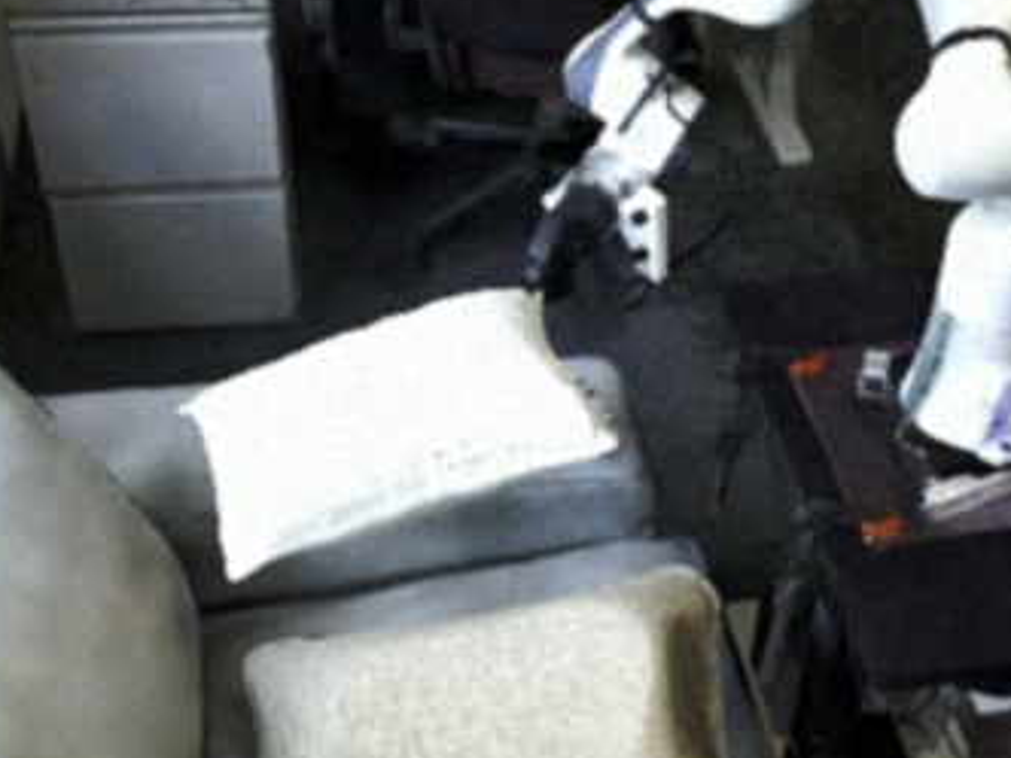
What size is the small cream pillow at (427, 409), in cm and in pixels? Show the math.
Actual span ≈ 37.4 cm
Opposite edges: (216, 484), (559, 363)
Span in the image = sqrt((559 - 216)^2 + (484 - 363)^2) = 364 px
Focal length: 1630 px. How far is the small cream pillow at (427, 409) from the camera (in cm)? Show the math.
Depth = focal length * actual span / span in the image = 1630 * 37.4 / 364 = 167.5 cm
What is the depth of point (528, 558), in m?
2.068
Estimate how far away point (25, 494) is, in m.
1.599
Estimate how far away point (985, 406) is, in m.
1.621
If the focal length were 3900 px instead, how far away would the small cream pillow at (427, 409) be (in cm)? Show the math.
Depth = focal length * actual span / span in the image = 3900 * 37.4 / 364 = 400.7 cm
